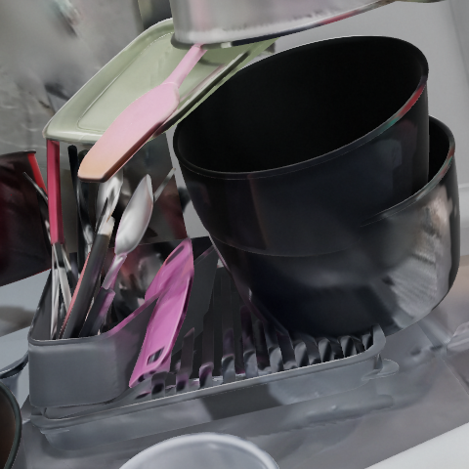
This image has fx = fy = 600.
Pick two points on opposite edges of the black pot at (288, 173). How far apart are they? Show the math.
Physical size ≈ 17.9 cm
Opposite edges: (188, 191), (428, 111)
Size in the image = √((428 − 188)² + (191 − 111)²) = 253 px
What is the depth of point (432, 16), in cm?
57.2
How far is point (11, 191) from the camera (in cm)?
47.3
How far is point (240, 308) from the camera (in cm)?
52.0
